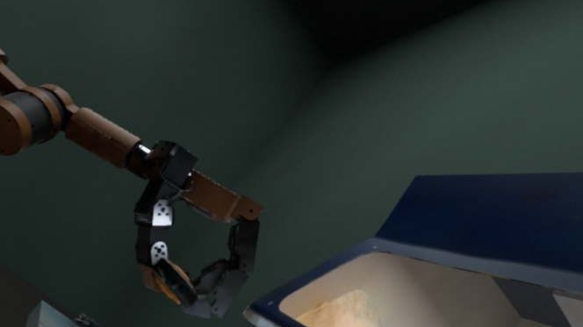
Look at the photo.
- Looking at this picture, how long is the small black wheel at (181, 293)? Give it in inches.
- 2.5 in
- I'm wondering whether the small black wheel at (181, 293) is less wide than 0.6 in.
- nope
